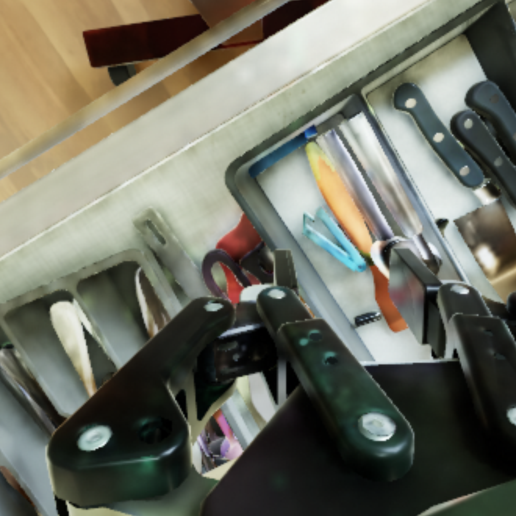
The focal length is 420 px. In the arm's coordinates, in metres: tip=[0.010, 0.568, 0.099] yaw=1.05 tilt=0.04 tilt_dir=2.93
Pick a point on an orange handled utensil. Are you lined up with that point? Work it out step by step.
Orange handled utensil: pixel (336, 194)
Where the gripper would land: (303, 188)
Error right in the image: about 0.025 m
Error up in the image: about -0.003 m
Image right, in the arm's axes = (cos(yaw), sin(yaw)) = (cos(1.05), sin(1.05)) = (0.498, 0.867)
Image up, in the arm's axes = (-sin(yaw), cos(yaw)) = (-0.867, 0.498)
Move = error right * image right + error up * image up = 0.025 * (0.498, 0.867) + (-0.003) * (-0.867, 0.498) = (0.015, 0.020) m
New position = tip + move = (0.010, 0.568) + (0.015, 0.020) = (0.025, 0.588) m
Distance to move = sqrt(0.015^2 + 0.020^2) = 0.025 m
Lined up (within 0.02 m)? 0.025 >= 0.02, so no
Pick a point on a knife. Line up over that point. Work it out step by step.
Knife: pixel (482, 103)
Where the gripper would land: (303, 188)
Error right in the image: about 0.131 m
Error up in the image: about 0.063 m
Image right, in the arm's axes = (cos(yaw), sin(yaw)) = (cos(1.05), sin(1.05)) = (0.498, 0.867)
Image up, in the arm's axes = (-sin(yaw), cos(yaw)) = (-0.867, 0.498)
Move = error right * image right + error up * image up = 0.131 * (0.498, 0.867) + 0.063 * (-0.867, 0.498) = (0.011, 0.145) m
New position = tip + move = (0.010, 0.568) + (0.011, 0.145) = (0.021, 0.713) m
Distance to move = sqrt(0.011^2 + 0.145^2) = 0.145 m
Lined up before the move (within 0.02 m)? 0.145 >= 0.02, so no
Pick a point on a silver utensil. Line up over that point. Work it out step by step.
Silver utensil: pixel (410, 222)
Where the gripper would land: (303, 188)
Error right in the image: about 0.075 m
Error up in the image: about -0.019 m
Image right, in the arm's axes = (cos(yaw), sin(yaw)) = (cos(1.05), sin(1.05)) = (0.498, 0.867)
Image up, in the arm's axes = (-sin(yaw), cos(yaw)) = (-0.867, 0.498)
Move = error right * image right + error up * image up = 0.075 * (0.498, 0.867) + (-0.019) * (-0.867, 0.498) = (0.054, 0.056) m
New position = tip + move = (0.010, 0.568) + (0.054, 0.056) = (0.064, 0.624) m
Distance to move = sqrt(0.054^2 + 0.056^2) = 0.078 m
Lined up before the move (within 0.02 m)? 0.078 >= 0.02, so no
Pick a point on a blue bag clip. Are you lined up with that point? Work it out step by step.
Blue bag clip: pixel (324, 243)
Where the gripper would land: (303, 188)
Error right in the image: about 0.015 m
Error up in the image: about -0.041 m
Image right, in the arm's axes = (cos(yaw), sin(yaw)) = (cos(1.05), sin(1.05)) = (0.498, 0.867)
Image up, in the arm's axes = (-sin(yaw), cos(yaw)) = (-0.867, 0.498)
Move = error right * image right + error up * image up = 0.015 * (0.498, 0.867) + (-0.041) * (-0.867, 0.498) = (0.043, -0.007) m
New position = tip + move = (0.010, 0.568) + (0.043, -0.007) = (0.053, 0.561) m
Distance to move = sqrt(0.043^2 + (-0.007)^2) = 0.044 m
Lined up (within 0.02 m)? 0.044 >= 0.02, so no
